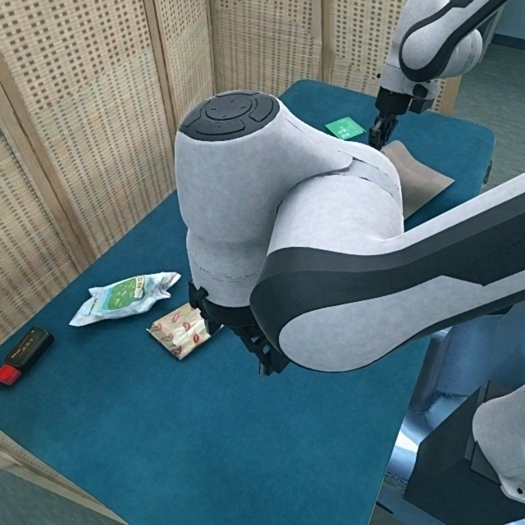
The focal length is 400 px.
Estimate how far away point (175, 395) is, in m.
0.696
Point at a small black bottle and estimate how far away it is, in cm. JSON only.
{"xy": [38, 337], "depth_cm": 73.1}
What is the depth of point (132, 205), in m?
1.359
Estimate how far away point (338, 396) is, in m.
0.700
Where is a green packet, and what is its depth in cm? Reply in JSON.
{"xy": [340, 131], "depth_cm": 124.0}
